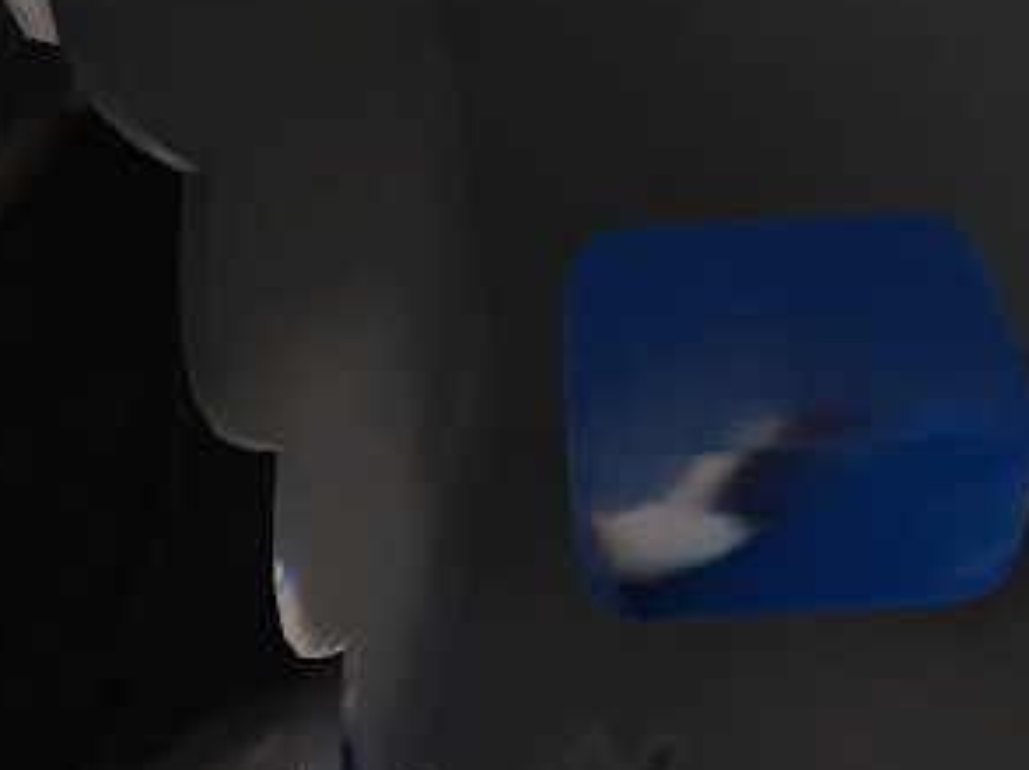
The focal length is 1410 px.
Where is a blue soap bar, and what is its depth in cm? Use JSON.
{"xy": [705, 411], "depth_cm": 14.5}
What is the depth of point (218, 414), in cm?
10.8
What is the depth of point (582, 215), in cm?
17.2
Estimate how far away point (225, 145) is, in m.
0.104
